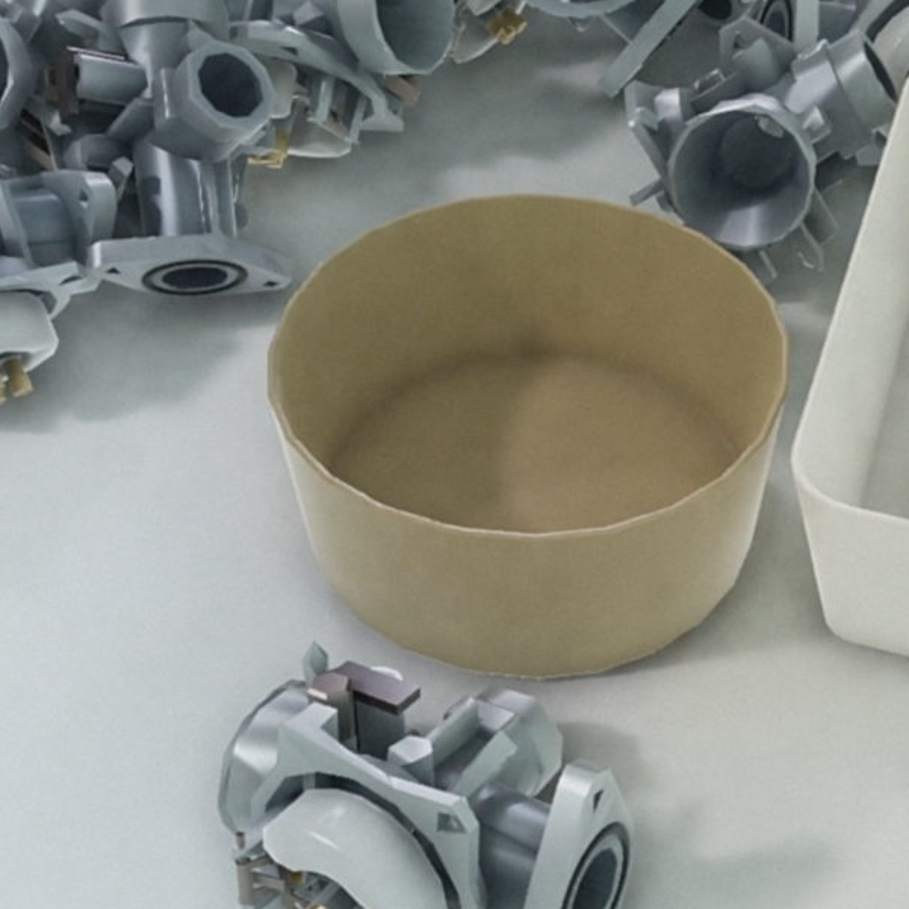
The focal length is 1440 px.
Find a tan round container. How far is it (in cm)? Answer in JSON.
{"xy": [460, 416], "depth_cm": 36.4}
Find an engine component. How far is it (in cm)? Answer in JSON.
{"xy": [404, 867], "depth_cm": 23.5}
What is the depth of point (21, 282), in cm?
34.3
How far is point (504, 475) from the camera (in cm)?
35.0
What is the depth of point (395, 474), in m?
0.350
